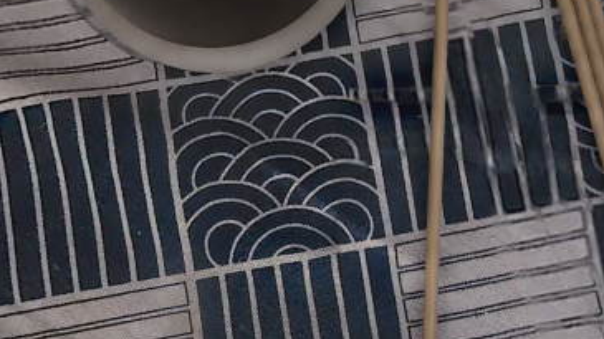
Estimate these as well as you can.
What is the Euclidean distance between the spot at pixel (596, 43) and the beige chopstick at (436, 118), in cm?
Around 6.9 centimeters.
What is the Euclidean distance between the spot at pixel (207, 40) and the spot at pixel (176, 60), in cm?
Around 2.1 centimeters.
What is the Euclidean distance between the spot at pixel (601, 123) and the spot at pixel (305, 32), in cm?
Around 11.8 centimeters.
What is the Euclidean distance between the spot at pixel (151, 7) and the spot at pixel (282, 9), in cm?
Around 4.6 centimeters.
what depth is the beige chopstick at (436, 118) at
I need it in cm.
Maybe 23.6 centimeters.
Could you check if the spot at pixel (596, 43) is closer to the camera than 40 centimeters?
Yes
